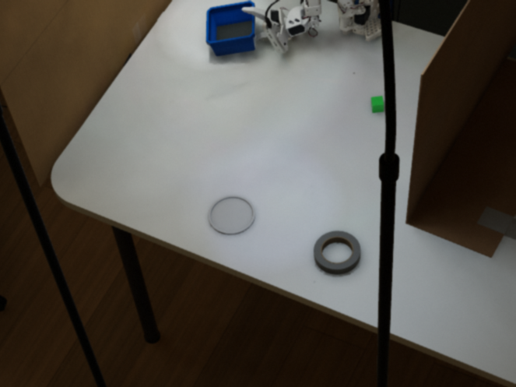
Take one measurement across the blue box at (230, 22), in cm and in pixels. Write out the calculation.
True size ≈ 11.8 cm
Opposite edges: (230, 4), (230, 54)
Size in the image = 54 - 4 = 50 px
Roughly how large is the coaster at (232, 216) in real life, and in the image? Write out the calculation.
True size ≈ 10.0 cm
Opposite edges: (207, 215), (255, 215)
Size in the image = 255 - 207 = 48 px
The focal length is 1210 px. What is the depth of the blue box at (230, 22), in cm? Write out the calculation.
Distance from the camera = focal length × true size / size in the image = 1210 × 11.8 / 50 = 285.6 cm
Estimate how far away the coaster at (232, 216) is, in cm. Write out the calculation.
Distance from the camera = focal length × true size / size in the image = 1210 × 10.0 / 48 = 252.1 cm
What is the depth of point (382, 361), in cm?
212.7
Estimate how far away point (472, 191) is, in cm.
252.4
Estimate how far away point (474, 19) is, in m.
2.276
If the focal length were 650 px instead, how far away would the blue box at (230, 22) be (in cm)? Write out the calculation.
Distance from the camera = focal length × true size / size in the image = 650 × 11.8 / 50 = 153.4 cm
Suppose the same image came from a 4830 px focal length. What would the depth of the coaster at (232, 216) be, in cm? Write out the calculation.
Distance from the camera = focal length × true size / size in the image = 4830 × 10.0 / 48 = 1006.2 cm
